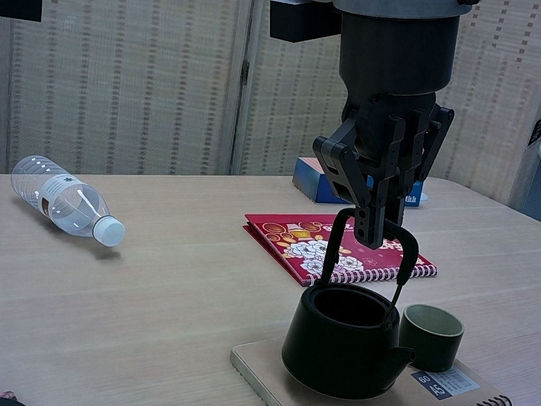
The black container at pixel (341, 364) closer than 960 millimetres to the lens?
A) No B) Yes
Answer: B
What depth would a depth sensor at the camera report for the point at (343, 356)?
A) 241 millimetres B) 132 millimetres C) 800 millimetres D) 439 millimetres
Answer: D
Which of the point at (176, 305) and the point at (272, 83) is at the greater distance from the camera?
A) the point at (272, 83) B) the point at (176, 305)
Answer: A
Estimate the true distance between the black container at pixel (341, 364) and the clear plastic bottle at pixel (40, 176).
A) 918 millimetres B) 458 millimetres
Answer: B
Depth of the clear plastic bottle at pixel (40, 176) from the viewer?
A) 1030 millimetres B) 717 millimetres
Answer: B
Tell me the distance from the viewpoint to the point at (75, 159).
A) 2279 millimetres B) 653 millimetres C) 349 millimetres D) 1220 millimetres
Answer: D
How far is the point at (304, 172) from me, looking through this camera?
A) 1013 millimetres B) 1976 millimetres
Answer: A
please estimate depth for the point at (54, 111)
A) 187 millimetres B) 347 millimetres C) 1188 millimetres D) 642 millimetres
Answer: C
